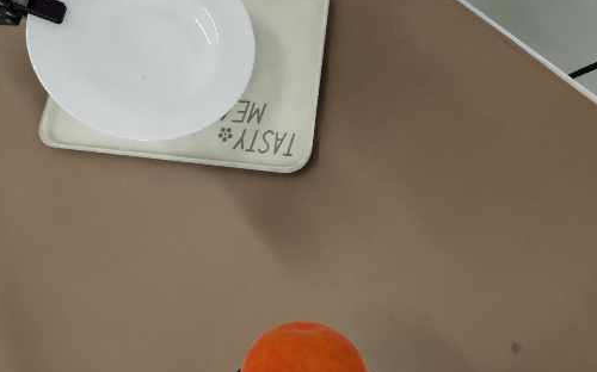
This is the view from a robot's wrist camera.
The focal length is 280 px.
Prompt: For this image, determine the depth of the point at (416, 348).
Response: 0.317 metres

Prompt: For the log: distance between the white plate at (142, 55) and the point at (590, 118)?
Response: 0.508 metres

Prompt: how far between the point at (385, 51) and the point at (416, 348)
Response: 0.346 metres

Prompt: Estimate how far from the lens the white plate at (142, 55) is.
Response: 0.298 metres

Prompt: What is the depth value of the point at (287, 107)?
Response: 0.357 metres

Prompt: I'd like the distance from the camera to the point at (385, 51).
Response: 0.361 metres

